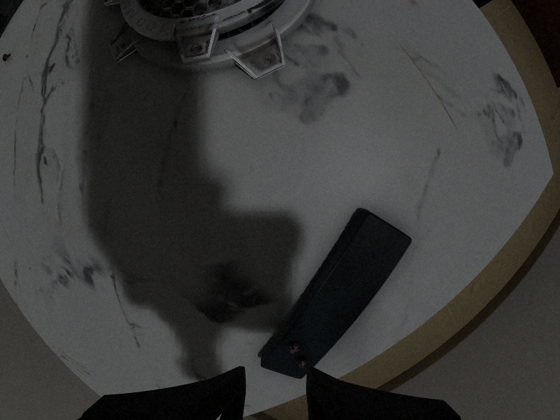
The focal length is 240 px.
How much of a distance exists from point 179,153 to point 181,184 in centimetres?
1.7

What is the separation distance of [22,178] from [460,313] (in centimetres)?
172.7

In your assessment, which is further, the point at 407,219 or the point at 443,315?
the point at 443,315

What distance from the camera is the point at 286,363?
13.5 centimetres

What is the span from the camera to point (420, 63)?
10.3cm

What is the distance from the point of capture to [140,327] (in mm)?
144

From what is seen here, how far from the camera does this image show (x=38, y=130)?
11.0 centimetres

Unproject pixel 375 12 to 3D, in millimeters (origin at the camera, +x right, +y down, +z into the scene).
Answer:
(54, -111, 97)

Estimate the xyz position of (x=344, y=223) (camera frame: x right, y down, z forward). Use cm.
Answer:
(3.4, 0.7, 12.4)

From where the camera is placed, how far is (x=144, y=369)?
6.14 inches

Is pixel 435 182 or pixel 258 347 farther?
pixel 258 347

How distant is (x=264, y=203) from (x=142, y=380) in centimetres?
20.7

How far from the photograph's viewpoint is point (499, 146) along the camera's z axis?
111 mm

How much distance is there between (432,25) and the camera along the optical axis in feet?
0.315

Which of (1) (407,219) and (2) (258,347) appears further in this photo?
(2) (258,347)

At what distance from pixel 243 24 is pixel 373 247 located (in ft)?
0.425

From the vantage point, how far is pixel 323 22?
0.100m
